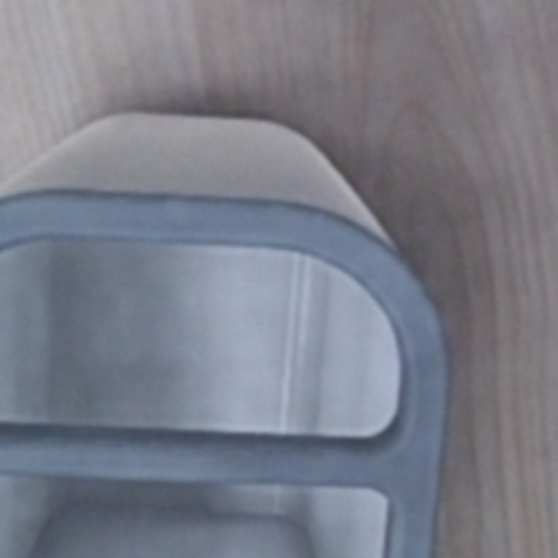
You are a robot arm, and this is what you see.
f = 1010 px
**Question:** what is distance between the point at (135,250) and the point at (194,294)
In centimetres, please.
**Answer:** 1.8 centimetres

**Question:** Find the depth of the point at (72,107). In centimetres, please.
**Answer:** 23.8 centimetres

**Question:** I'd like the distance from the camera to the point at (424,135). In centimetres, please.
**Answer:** 24.4 centimetres

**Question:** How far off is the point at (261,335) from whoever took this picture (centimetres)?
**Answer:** 25.4 centimetres

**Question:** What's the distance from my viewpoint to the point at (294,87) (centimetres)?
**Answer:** 23.9 centimetres

